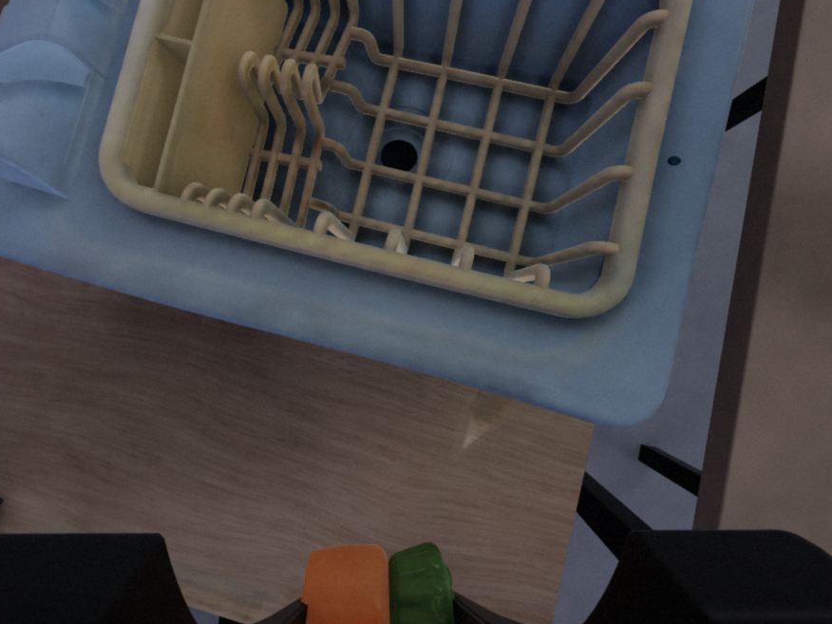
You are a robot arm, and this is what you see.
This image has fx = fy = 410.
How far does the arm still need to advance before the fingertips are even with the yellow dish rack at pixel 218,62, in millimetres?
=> ~68 millimetres
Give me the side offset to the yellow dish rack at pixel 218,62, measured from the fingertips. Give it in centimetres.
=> 5.9 centimetres left
